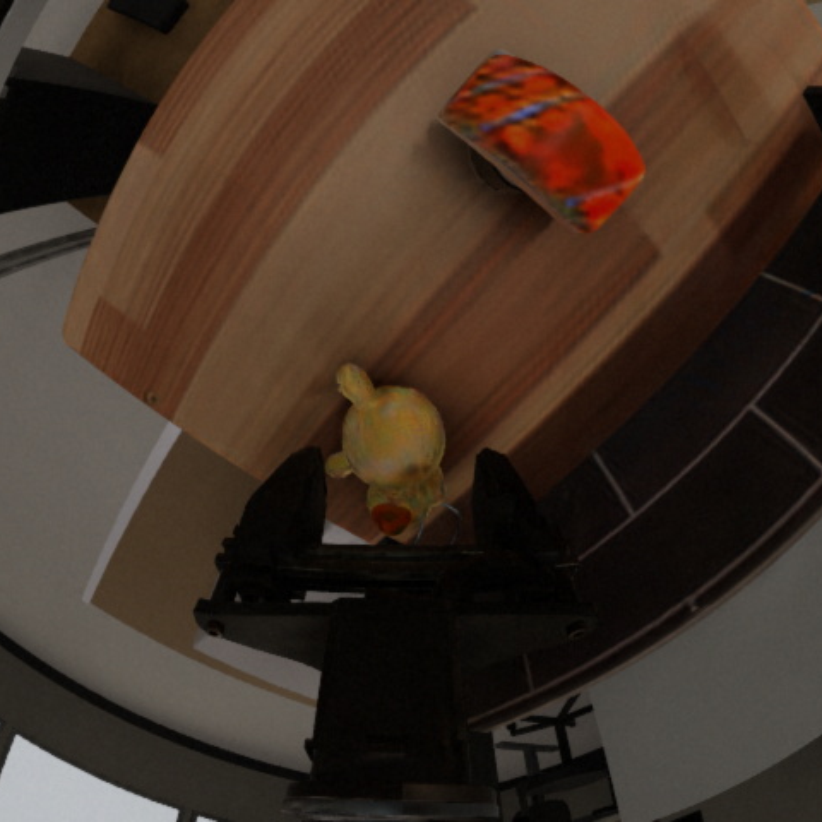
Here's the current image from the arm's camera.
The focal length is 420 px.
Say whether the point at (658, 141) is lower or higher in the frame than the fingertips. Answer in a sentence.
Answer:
The point at (658, 141) is higher in the frame.
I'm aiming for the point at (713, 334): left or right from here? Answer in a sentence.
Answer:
Aligning the TCP with the point at (713, 334) requires a shift to the right.
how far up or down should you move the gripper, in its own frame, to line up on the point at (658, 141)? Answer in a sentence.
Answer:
For the arm to point straight at the point at (658, 141), its up/down shift in the gripper's own frame is 12.5 cm up.
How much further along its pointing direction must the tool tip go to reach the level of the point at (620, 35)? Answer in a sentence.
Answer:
In the pointing direction, the distance still to close between the jaws and the point at (620, 35) is 3.9 cm.
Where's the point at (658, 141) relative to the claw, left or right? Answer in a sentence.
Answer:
To grasp the point at (658, 141), the jaws have to slide right.
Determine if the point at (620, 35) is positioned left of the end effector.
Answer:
No
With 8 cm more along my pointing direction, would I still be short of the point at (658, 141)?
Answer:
No
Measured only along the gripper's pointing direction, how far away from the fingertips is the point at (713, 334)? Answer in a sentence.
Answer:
Along where the gripper points, the separation between its tips and the point at (713, 334) is 4.0 cm.
